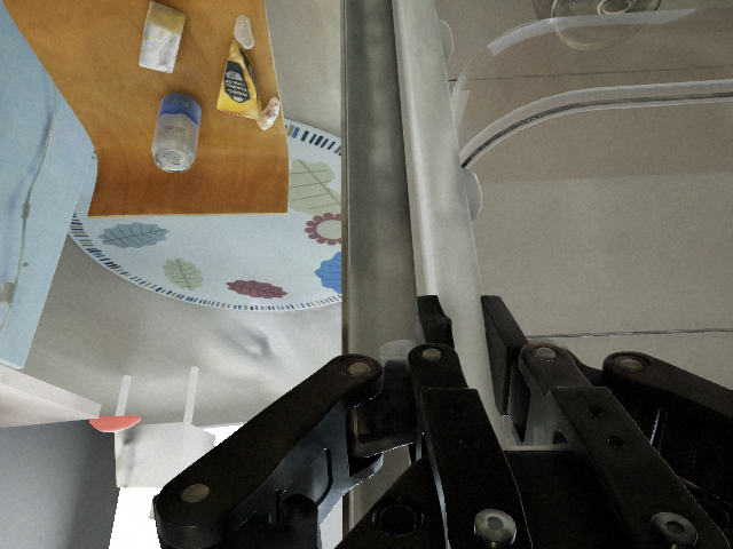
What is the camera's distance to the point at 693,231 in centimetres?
28.0

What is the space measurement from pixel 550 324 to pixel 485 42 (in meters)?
0.22

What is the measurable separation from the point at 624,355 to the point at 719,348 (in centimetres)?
15.9

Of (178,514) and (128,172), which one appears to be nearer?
(178,514)

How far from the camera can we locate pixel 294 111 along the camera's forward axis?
65.01 inches

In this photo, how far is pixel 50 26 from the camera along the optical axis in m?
0.73

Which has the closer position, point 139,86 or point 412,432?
point 412,432

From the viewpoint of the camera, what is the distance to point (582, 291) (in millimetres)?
265

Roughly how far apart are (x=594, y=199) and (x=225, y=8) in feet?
2.04

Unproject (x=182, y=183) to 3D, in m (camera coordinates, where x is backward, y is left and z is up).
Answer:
(-0.951, 0.335, 0.166)

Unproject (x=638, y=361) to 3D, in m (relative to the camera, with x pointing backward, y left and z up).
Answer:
(-0.125, -0.065, -0.021)

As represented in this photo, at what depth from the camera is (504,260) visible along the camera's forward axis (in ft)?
0.91

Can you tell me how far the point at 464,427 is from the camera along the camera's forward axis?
9.4cm

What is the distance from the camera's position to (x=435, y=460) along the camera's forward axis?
3.41 inches

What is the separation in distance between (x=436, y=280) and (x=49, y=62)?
0.85 meters

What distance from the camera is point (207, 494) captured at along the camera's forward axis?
85mm

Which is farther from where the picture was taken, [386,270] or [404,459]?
[386,270]
